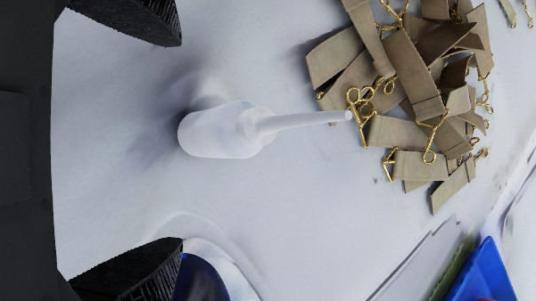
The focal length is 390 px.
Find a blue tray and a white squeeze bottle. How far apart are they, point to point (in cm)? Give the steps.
Blue tray: pixel (497, 286), depth ≈ 59.0 cm
White squeeze bottle: pixel (211, 134), depth ≈ 22.5 cm
Gap across the image ≈ 43.8 cm
Depth gap = 59.0 - 22.5 = 36.5 cm
Distance = √(gap across the image² + depth gap²) = √(43.8² + 36.5²) = 57.0 cm
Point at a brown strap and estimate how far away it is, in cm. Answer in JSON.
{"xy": [480, 17], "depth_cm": 45.8}
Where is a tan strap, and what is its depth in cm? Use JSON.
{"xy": [370, 41], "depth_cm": 39.2}
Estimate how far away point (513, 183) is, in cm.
64.1
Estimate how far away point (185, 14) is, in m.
0.291
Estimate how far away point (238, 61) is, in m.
0.322
